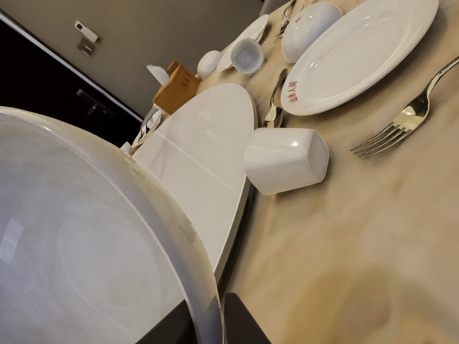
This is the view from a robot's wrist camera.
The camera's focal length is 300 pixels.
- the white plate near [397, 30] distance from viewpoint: 34.1 centimetres.
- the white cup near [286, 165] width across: 8.7 centimetres.
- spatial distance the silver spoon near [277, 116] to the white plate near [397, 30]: 17.7 centimetres.
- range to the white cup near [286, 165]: 28.1 centimetres.
